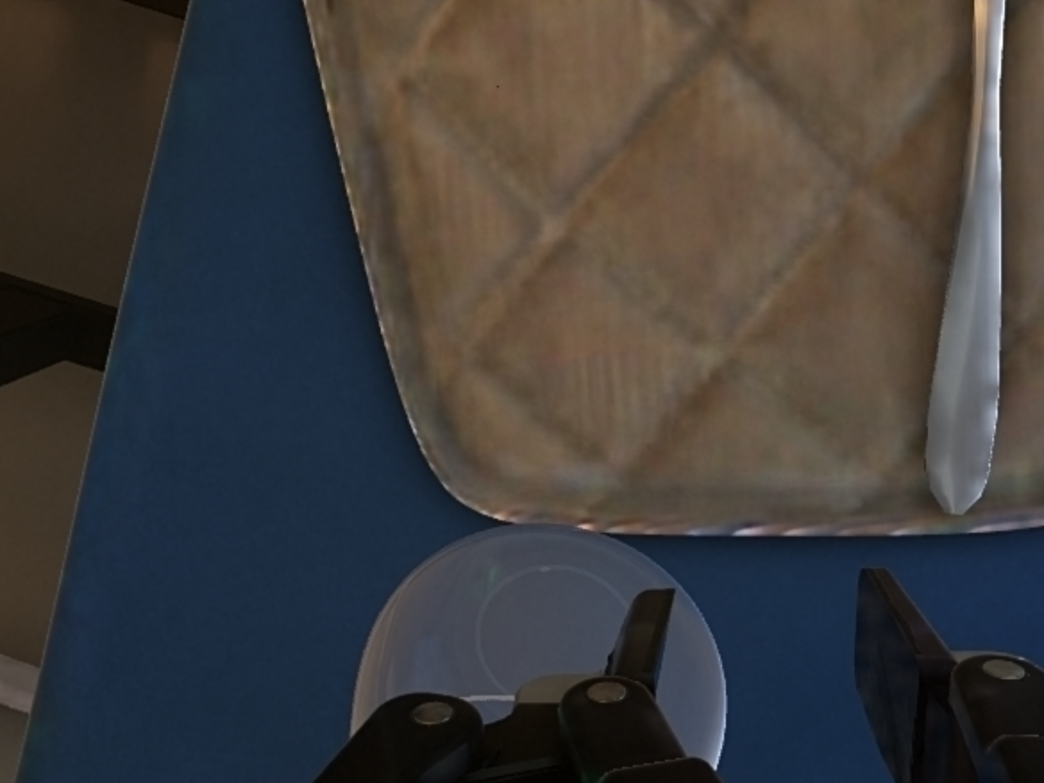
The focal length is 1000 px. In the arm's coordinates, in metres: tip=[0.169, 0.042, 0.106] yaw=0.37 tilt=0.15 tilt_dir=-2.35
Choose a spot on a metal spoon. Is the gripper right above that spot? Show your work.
Metal spoon: pixel (962, 333)
Going straight down, the gripper lands at: (728, 427)
Offset right in the picture ~ 0.058 m
Offset up in the picture ~ 0.026 m
Picture right, in the arm's axes = (cos(yaw), sin(yaw)) = (cos(0.37), sin(0.37)) = (0.932, 0.362)
Picture up, in the arm's axes = (-sin(yaw), cos(yaw)) = (-0.362, 0.932)
Move = offset right * picture right + offset up * picture up = 0.058 * (0.932, 0.362) + 0.026 * (-0.362, 0.932) = (0.045, 0.045) m
Target = tip + move = (0.169, 0.042) + (0.045, 0.045) = (0.214, 0.087) m
Distance to move = sqrt(0.045**2 + 0.045**2) = 0.064 m
Lined up (within 0.02 m)? 0.064 >= 0.02, so no
